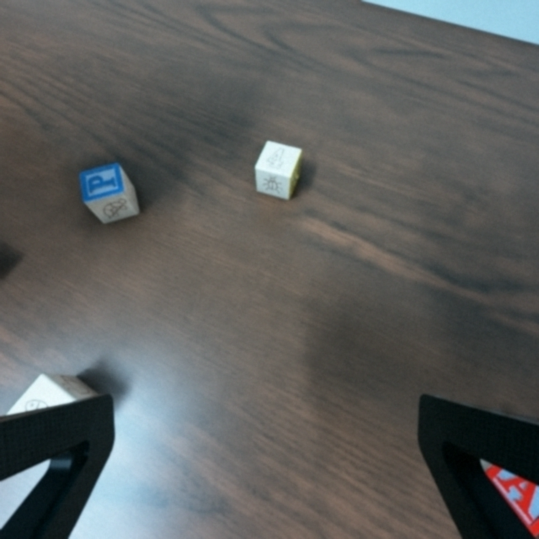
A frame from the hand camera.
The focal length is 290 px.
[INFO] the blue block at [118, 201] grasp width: 4.4 cm
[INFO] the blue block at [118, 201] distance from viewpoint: 22.8 cm
